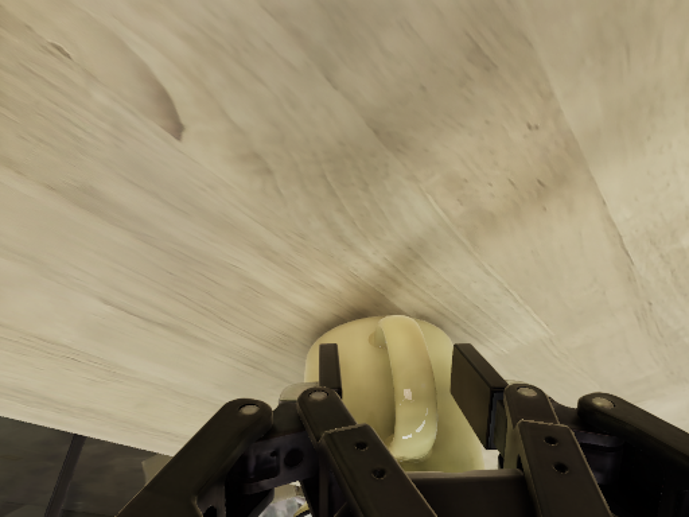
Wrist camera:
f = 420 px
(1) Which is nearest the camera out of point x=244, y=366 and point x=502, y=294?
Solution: point x=502, y=294
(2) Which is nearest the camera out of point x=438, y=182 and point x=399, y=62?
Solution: point x=399, y=62
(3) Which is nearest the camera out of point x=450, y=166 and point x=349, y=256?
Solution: point x=450, y=166
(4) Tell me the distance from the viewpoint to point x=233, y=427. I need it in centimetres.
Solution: 10.1
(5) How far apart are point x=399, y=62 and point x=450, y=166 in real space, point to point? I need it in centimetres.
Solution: 4.4
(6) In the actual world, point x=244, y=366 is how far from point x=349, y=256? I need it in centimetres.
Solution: 11.5
